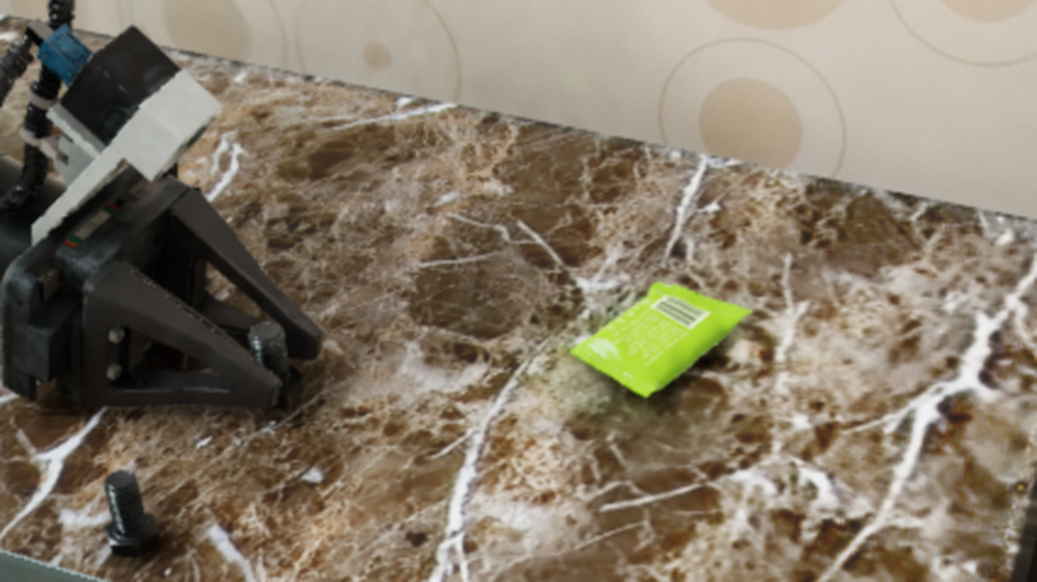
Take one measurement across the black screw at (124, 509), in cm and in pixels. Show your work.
Actual size ≈ 3.4 cm
Edges: (112, 472), (140, 557)
Size in the image = √((140 - 112)² + (557 - 472)²) = 89 px
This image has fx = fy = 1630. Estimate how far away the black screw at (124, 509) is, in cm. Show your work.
Distance = focal length · actual size / size in the image = 1630 · 3.4 / 89 = 62.3 cm
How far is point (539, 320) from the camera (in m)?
0.72
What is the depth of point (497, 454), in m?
0.65
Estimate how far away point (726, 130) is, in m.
0.90
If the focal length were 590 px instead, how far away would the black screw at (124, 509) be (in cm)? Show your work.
Distance = focal length · actual size / size in the image = 590 · 3.4 / 89 = 22.5 cm
